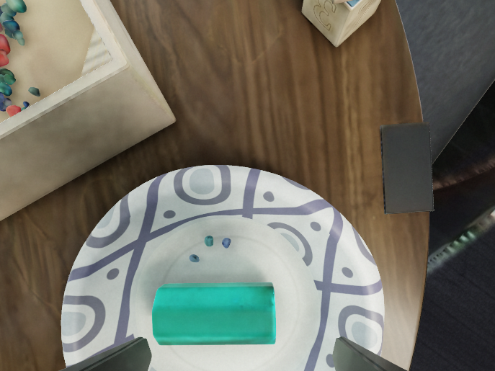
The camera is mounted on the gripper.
Tell me the actual length of the green cylinder block @ column 233, row 315. Answer in a sentence.
It comes to about 59 mm.
Can the hand, opened 70 mm, get around the green cylinder block @ column 233, row 315? (Y/N)
Y
Estimate the real-world distance between the wooden number blocks @ column 333, row 24 and the green cylinder block @ column 233, row 315. Tell me briefly.
Estimated: 157 mm.
